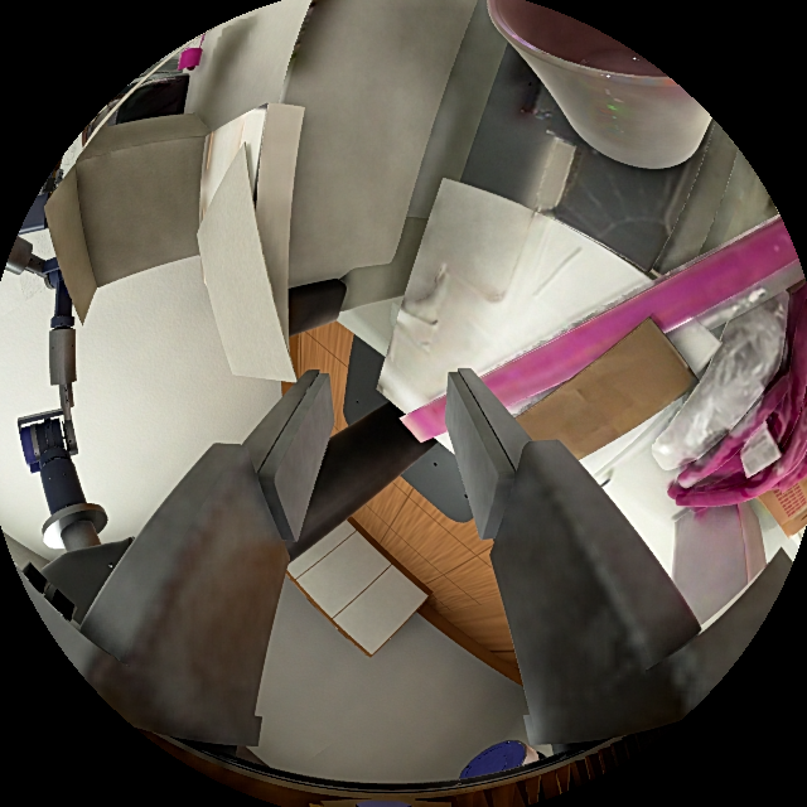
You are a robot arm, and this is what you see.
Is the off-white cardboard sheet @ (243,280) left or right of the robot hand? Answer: left
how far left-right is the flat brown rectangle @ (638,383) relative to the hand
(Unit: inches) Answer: right by 5.4in
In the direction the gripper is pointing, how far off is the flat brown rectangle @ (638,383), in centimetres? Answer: 3.2cm
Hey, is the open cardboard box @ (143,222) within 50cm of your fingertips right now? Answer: yes
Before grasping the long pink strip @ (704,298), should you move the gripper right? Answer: yes
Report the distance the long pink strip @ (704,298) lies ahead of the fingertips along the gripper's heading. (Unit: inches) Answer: 0.4in
